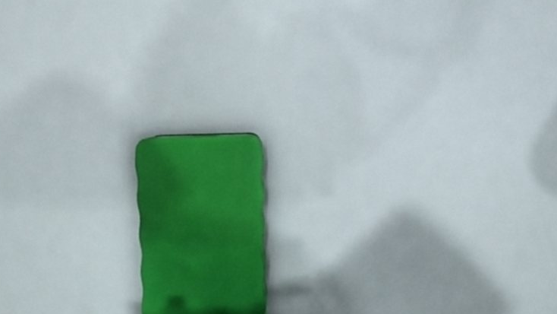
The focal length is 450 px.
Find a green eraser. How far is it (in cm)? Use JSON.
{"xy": [209, 258], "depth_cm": 19.8}
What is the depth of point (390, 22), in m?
0.22
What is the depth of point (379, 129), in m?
0.22
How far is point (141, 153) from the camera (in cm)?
19.7
